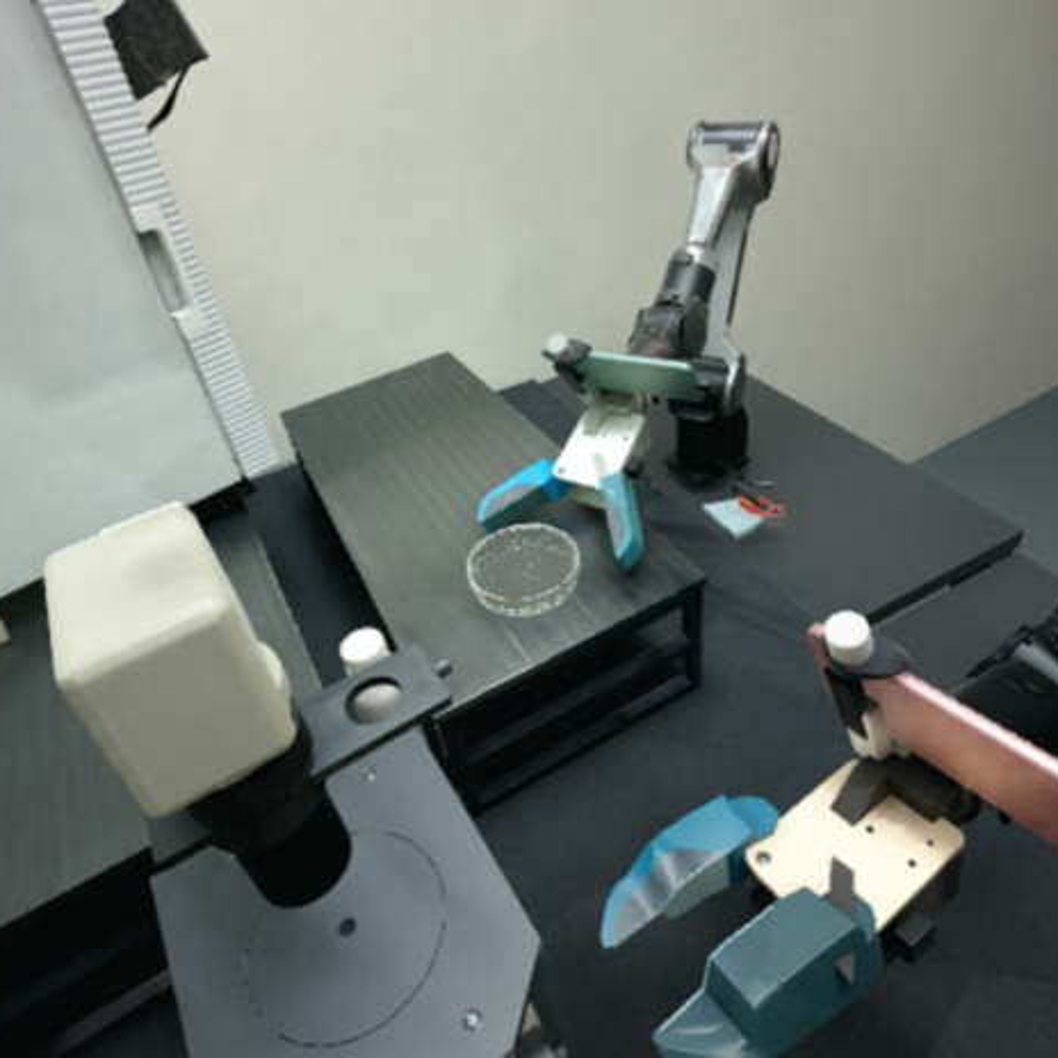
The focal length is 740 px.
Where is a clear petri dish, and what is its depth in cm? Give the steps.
Position in the image: (550, 566)
Opposite edges: (467, 566), (579, 566)
Size in pixels = 579 − 467 = 112 px
Physical size ≈ 10.1 cm
Depth = focal length × physical size ÷ size in pixels = 740 × 10.1 ÷ 112 = 66.7 cm
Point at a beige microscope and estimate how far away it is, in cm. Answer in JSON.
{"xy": [297, 933], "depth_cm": 40.8}
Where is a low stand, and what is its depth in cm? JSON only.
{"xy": [352, 445], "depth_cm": 90.4}
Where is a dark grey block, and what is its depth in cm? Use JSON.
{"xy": [163, 44], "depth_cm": 59.1}
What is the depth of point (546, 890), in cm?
59.5
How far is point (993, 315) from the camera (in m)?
2.049
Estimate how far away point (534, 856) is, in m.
0.618
